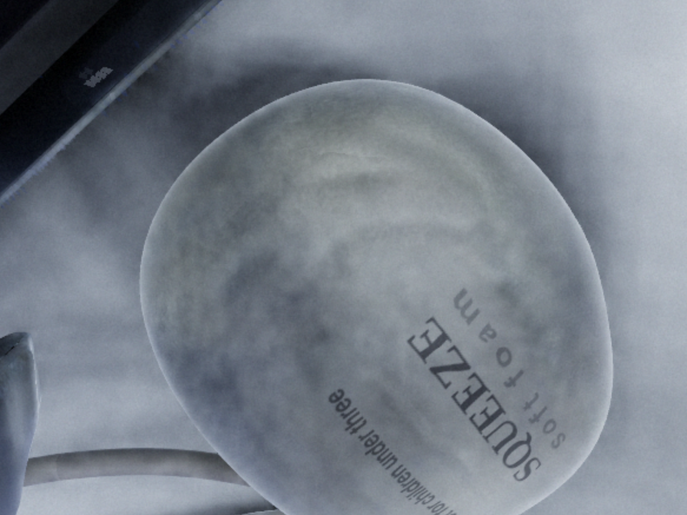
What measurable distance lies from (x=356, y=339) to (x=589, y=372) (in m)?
0.035

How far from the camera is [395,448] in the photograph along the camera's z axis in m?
0.104

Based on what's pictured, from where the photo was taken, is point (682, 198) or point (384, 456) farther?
point (682, 198)

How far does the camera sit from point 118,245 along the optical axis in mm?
150

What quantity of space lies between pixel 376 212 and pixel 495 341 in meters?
0.021

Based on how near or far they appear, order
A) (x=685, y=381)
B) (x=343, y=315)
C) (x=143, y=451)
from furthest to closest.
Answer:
(x=685, y=381)
(x=143, y=451)
(x=343, y=315)

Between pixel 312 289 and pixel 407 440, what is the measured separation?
0.87 inches

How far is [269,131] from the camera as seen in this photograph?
0.346 ft

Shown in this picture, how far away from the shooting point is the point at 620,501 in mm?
163

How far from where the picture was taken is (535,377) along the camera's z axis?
4.18 inches

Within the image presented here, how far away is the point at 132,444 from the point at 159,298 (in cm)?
6.4

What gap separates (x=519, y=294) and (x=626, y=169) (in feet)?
0.171

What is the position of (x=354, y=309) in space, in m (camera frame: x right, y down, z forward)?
(0.001, 0.006, 0.098)

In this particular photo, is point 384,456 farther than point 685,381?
No

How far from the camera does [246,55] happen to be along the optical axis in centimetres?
14.0

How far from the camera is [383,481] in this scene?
0.107 meters

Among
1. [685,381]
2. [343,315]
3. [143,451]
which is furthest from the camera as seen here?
[685,381]

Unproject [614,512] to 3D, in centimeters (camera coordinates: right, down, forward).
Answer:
(5.1, 4.8, 16.3)

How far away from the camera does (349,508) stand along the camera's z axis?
11.0 cm

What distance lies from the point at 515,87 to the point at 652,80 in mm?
21

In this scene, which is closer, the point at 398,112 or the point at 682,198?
the point at 398,112

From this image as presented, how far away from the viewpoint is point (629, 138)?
14.2 cm

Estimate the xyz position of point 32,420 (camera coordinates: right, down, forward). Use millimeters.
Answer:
(-37, 19, 105)
